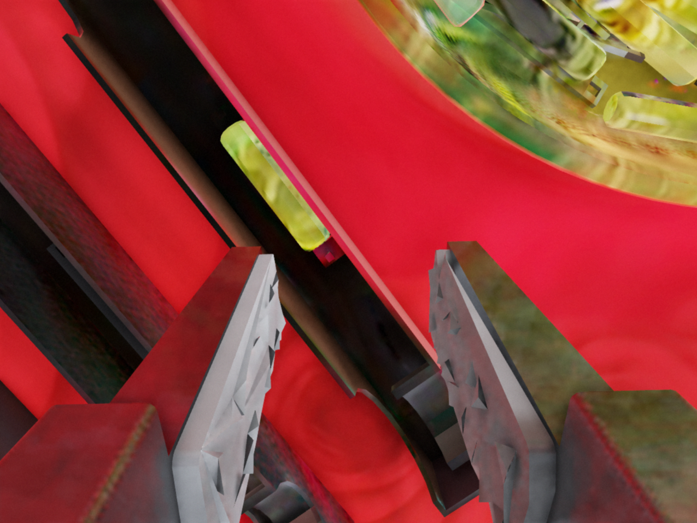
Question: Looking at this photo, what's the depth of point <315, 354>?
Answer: The depth is 4.7 inches.

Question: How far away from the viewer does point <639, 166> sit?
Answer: Somewhere near 4.3 inches.

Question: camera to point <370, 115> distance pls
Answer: Somewhere near 5.3 inches.

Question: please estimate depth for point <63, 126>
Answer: It's roughly 5.3 inches from the lens.

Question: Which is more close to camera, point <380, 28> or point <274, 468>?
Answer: Point <380, 28>, I think.

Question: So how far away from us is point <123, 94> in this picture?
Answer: Estimated at 4.5 inches.

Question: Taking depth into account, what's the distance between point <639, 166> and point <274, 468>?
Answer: ~4.9 inches

